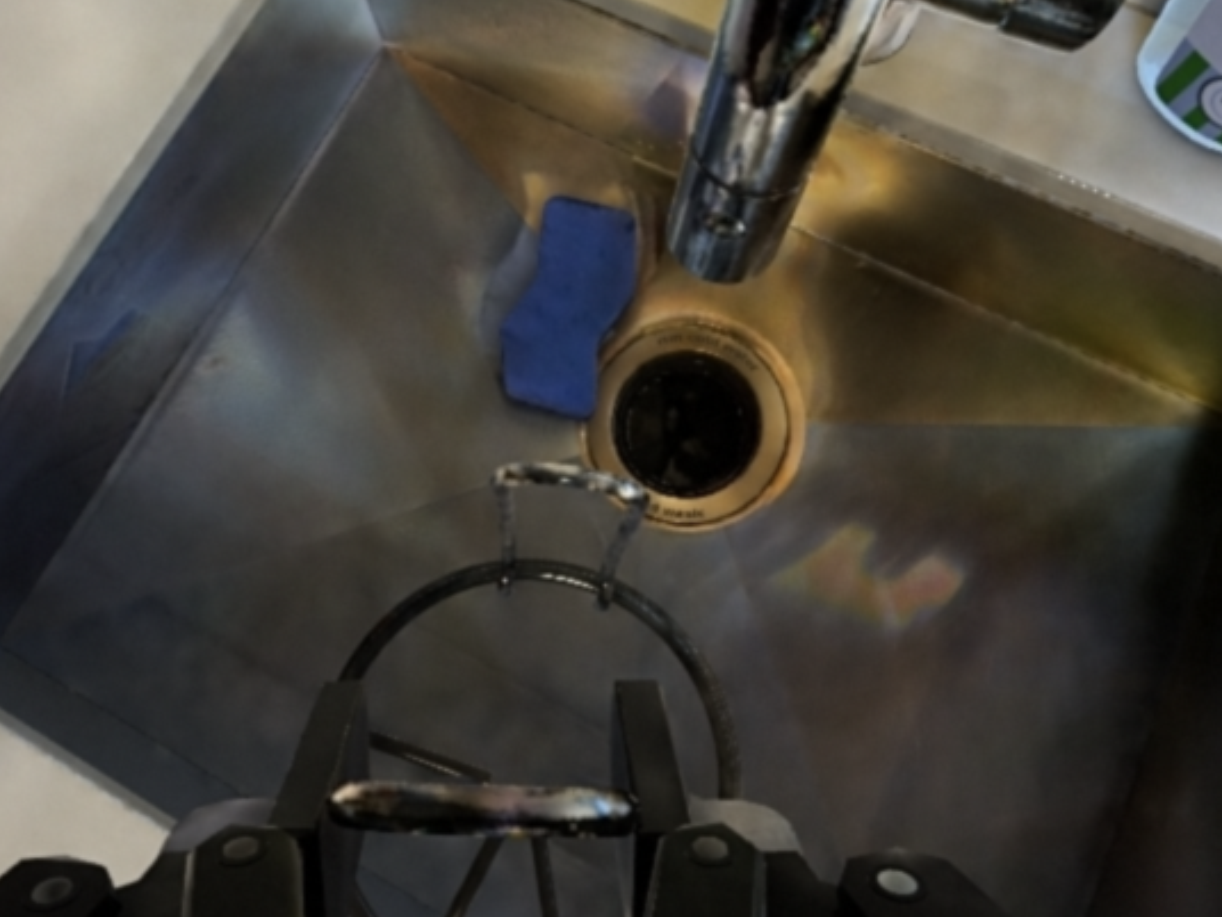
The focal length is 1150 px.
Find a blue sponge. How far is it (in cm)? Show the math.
Position in the image: (600, 247)
Endpoints: (534, 407), (603, 205)
Span in pixels = sqrt((603 - 534)^2 + (407 - 205)^2) = 213 px
Physical span ≈ 12.8 cm
Depth = focal length * physical span / span in pixels = 1150 * 12.8 / 213 = 69.1 cm
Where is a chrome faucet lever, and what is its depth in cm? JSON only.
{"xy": [1077, 5], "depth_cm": 45.5}
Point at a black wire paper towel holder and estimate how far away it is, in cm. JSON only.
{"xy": [459, 810], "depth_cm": 12.4}
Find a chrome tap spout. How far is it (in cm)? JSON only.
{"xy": [771, 126], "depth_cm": 22.5}
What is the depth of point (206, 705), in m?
0.62
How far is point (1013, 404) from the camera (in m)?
0.65
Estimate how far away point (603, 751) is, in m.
0.60
